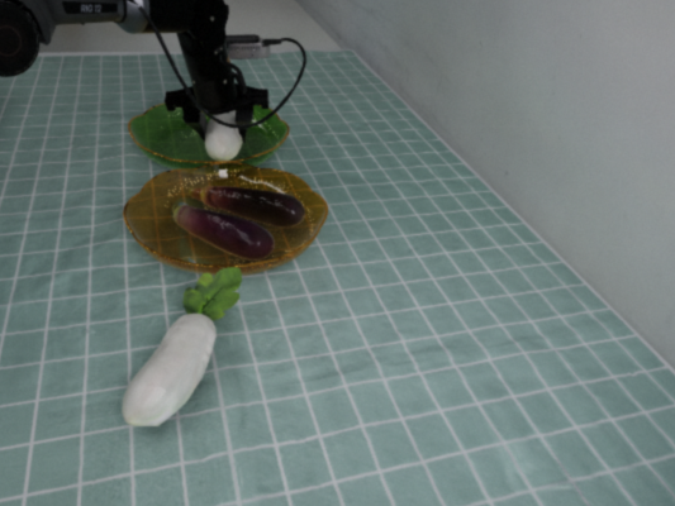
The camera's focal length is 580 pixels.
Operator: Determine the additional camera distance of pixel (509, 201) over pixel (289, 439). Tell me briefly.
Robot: Estimated 39.0 centimetres.
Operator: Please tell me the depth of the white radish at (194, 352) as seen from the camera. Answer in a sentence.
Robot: The camera is 50.7 centimetres from the white radish at (194, 352).
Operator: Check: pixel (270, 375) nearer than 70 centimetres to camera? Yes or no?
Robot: Yes.
